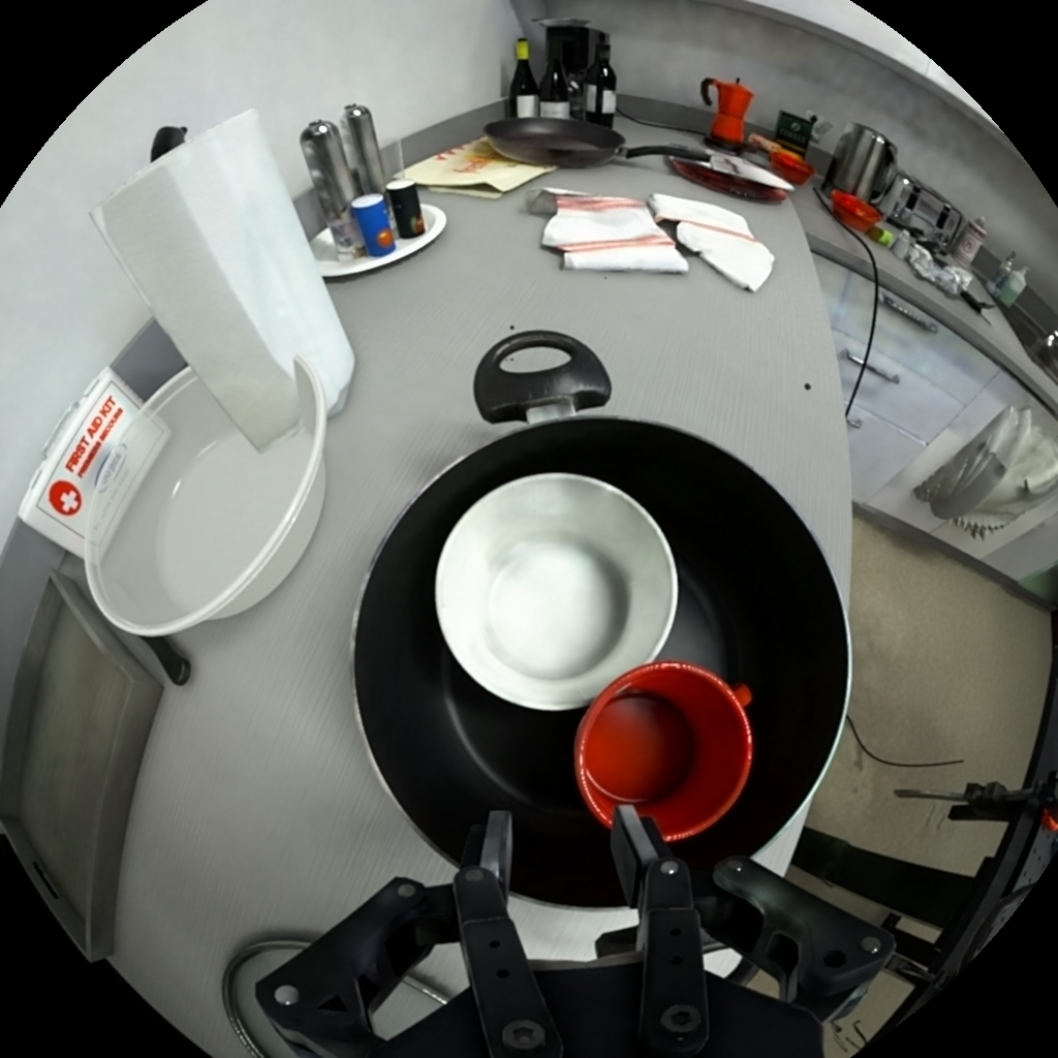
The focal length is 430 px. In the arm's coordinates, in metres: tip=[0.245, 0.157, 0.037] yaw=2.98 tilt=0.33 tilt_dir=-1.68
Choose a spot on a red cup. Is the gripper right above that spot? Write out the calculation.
Red cup: pixel (688, 778)
Going straight down, the gripper lands at: (551, 779)
Offset right in the image ~ 0.087 m
Offset up in the image ~ -0.004 m
Image right, in the arm's axes = (cos(yaw), sin(yaw)) = (cos(2.98), sin(2.98)) = (-0.987, 0.161)
Image up, in the arm's axes = (-sin(yaw), cos(yaw)) = (-0.161, -0.987)
Move = offset right * image right + offset up * image up = 0.087 * (-0.987, 0.161) + (-0.004) * (-0.161, -0.987) = (-0.085, 0.018) m
New position = tip + move = (0.245, 0.157) + (-0.085, 0.018) = (0.160, 0.175) m
Length of the move = sqrt((-0.085)**2 + 0.018**2) = 0.087 m
Lined up (within 0.02 m)? 0.087 >= 0.02, so no
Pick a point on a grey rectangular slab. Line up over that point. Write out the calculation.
Grey rectangular slab: pixel (99, 751)
Going straight down, the gripper lands at: (551, 779)
Offset right in the image ~ -0.428 m
Offset up in the image ~ -0.059 m (measured in the arm's xy plane; from this camera angle, the point appears above the landing spot)
Image right, in the arm's axes = (cos(yaw), sin(yaw)) = (cos(2.98), sin(2.98)) = (-0.987, 0.161)
Image up, in the arm's axes = (-sin(yaw), cos(yaw)) = (-0.161, -0.987)
Move = offset right * image right + offset up * image up = -0.428 * (-0.987, 0.161) + (-0.059) * (-0.161, -0.987) = (0.432, -0.011) m
New position = tip + move = (0.245, 0.157) + (0.432, -0.011) = (0.677, 0.146) m
Length of the move = sqrt(0.432**2 + (-0.011)**2) = 0.432 m
Lined up before the move (within 0.02 m)? 0.432 >= 0.02, so no
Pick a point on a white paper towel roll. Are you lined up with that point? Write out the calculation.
White paper towel roll: pixel (219, 259)
Going straight down, the gripper lands at: (551, 779)
Offset right in the image ~ -0.220 m
Offset up in the image ~ 0.294 m
Image right, in the arm's axes = (cos(yaw), sin(yaw)) = (cos(2.98), sin(2.98)) = (-0.987, 0.161)
Image up, in the arm's axes = (-sin(yaw), cos(yaw)) = (-0.161, -0.987)
Move = offset right * image right + offset up * image up = -0.220 * (-0.987, 0.161) + 0.294 * (-0.161, -0.987) = (0.170, -0.326) m
New position = tip + move = (0.245, 0.157) + (0.170, -0.326) = (0.415, -0.169) m
Length of the move = sqrt(0.170**2 + (-0.326)**2) = 0.368 m
Lined up (within 0.02 m)? 0.368 >= 0.02, so no
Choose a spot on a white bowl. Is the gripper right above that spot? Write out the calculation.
White bowl: pixel (546, 615)
Going straight down, the gripper lands at: (551, 779)
Offset right in the image ~ -0.003 m
Offset up in the image ~ 0.109 m
Image right, in the arm's axes = (cos(yaw), sin(yaw)) = (cos(2.98), sin(2.98)) = (-0.987, 0.161)
Image up, in the arm's axes = (-sin(yaw), cos(yaw)) = (-0.161, -0.987)
Move = offset right * image right + offset up * image up = -0.003 * (-0.987, 0.161) + 0.109 * (-0.161, -0.987) = (-0.015, -0.108) m
New position = tip + move = (0.245, 0.157) + (-0.015, -0.108) = (0.230, 0.049) m
Length of the move = sqrt((-0.015)**2 + (-0.108)**2) = 0.109 m
Lined up (within 0.02 m)? 0.109 >= 0.02, so no
